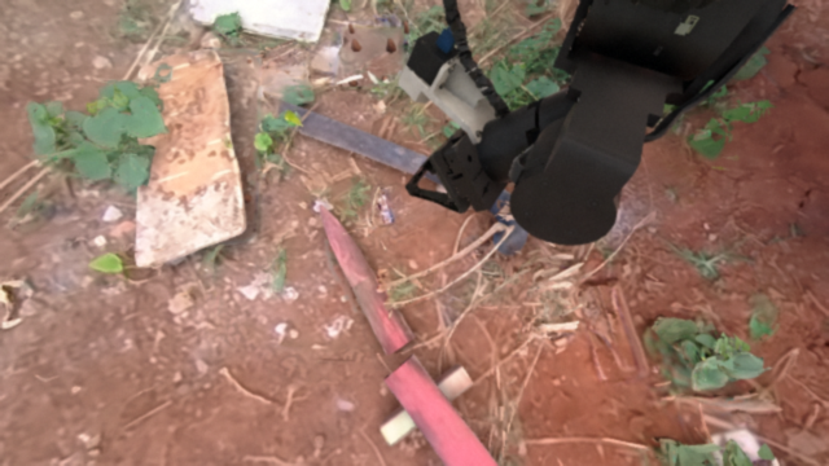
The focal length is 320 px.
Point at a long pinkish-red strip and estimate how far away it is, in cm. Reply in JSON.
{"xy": [443, 421], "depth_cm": 31.4}
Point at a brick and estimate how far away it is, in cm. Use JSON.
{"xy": [394, 425], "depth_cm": 32.8}
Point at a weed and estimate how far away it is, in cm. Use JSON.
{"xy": [670, 329], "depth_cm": 35.7}
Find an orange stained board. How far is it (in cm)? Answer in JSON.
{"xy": [178, 188], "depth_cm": 43.2}
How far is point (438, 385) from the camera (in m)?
0.338
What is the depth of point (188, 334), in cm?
39.4
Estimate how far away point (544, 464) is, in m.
0.348
